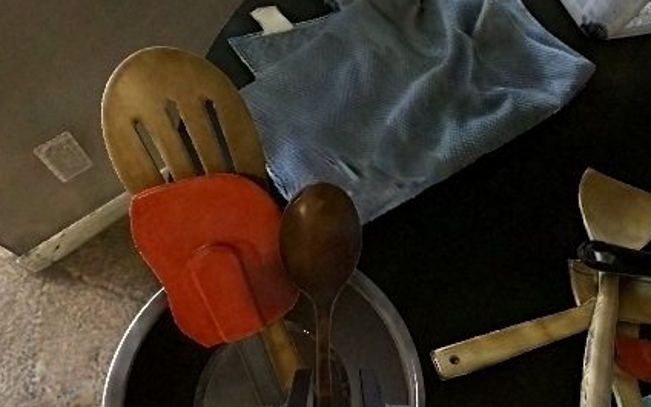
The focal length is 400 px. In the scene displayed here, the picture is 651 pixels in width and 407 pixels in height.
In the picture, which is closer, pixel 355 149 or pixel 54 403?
pixel 355 149

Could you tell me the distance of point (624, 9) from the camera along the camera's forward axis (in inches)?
20.70

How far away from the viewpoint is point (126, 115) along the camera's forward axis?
15.7cm

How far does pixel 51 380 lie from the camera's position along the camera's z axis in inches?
37.81

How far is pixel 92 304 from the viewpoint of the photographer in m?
1.054

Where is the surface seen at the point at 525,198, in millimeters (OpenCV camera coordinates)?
(219, -3, 437)

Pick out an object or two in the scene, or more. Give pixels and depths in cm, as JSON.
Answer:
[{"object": "red-orange spatula", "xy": [200, 263], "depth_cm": 17.9}, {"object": "light wooden slotted spoon", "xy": [148, 95], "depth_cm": 15.6}, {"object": "wooden spatula", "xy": [591, 383], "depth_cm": 31.1}, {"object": "blue-grey cloth", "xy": [392, 52], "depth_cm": 48.7}]

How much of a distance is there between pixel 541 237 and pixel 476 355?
0.514 feet

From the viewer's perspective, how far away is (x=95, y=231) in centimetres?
112.4

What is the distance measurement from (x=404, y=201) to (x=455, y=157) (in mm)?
81

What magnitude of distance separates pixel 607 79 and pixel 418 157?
0.311 meters

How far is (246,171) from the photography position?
179 mm

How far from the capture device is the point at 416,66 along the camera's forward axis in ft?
1.604

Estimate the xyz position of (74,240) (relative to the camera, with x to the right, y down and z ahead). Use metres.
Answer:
(-0.663, 0.103, 1.088)

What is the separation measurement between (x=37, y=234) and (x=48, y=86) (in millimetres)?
412

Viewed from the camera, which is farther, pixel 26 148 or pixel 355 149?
pixel 26 148

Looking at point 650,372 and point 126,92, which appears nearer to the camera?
point 126,92

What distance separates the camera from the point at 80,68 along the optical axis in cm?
79.6
